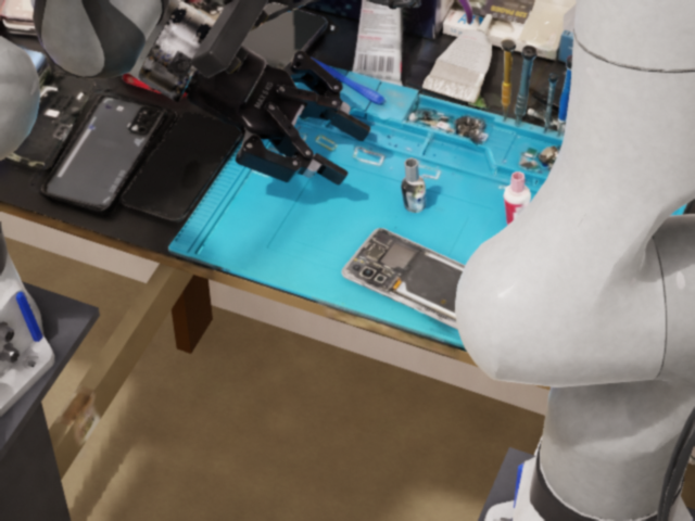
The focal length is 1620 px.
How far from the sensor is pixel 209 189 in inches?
65.01

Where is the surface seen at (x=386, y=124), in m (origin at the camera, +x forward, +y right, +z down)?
(1.715, 0.041, -0.144)

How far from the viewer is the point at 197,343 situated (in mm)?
2504

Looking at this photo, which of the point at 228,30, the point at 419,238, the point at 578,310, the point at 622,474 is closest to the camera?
the point at 578,310

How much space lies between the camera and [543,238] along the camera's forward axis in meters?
1.041

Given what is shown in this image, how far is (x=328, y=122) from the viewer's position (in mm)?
1717

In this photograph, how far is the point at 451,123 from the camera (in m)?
1.709

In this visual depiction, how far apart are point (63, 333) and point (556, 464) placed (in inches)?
20.78

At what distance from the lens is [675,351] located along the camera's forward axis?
1.059 m

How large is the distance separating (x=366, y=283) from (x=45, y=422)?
13.71 inches

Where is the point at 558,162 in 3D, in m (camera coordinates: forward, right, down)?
(1.046, 0.136, -0.063)

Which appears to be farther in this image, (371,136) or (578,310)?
(371,136)

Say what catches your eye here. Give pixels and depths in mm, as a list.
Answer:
- dark grey phone (124, 141): 1695 mm
- black phone (207, 141): 1695 mm
- small grey bottle (412, 179): 1595 mm
- gold screwdriver (510, 41): 1615 mm

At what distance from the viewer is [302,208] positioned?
163.6 centimetres

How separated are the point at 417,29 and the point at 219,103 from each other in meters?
0.328

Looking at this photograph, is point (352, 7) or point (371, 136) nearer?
point (371, 136)

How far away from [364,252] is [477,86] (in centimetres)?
26.3

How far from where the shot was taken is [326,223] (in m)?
1.622
